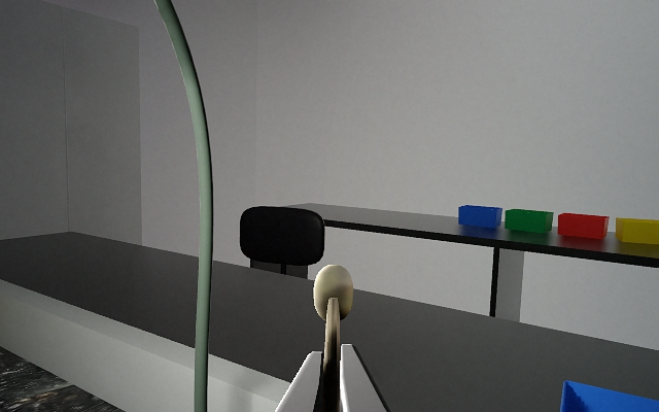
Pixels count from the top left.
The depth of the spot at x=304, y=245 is 192.6 centimetres.
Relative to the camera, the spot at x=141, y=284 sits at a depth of 116.5 centimetres.
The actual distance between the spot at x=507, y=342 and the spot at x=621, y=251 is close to 119.4 centimetres.
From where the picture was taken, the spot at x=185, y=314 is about 96.2 centimetres away.
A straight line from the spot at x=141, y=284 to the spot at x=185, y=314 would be 26.7 centimetres long.
